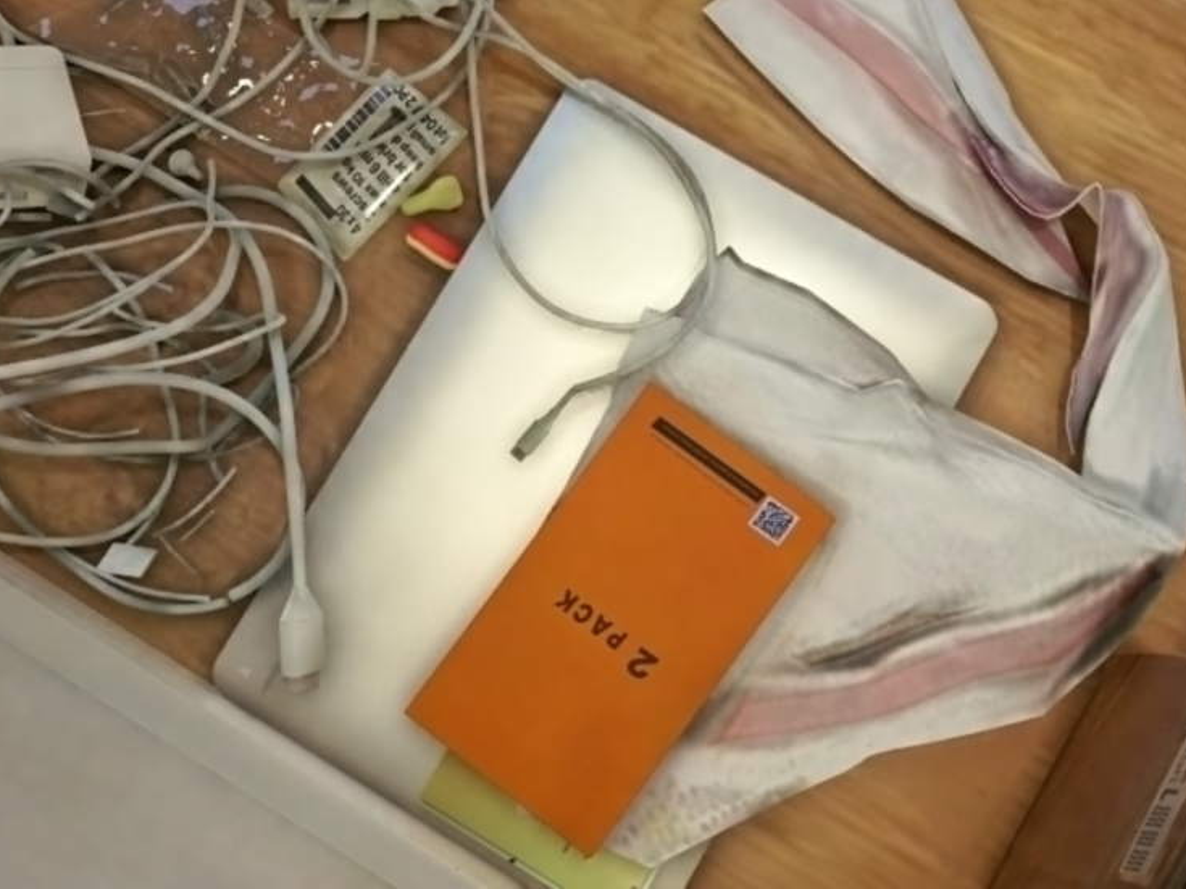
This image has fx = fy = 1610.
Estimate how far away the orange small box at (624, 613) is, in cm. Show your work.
Actual span ≈ 17.0 cm
Edges: (497, 785), (745, 450)
Span in pixels = √((745 - 497)² + (785 - 450)²) = 417 px
Depth = focal length · actual span / span in pixels = 1610 · 17.0 / 417 = 65.6 cm
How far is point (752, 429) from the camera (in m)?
0.68
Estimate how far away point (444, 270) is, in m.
0.72
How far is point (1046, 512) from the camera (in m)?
0.66
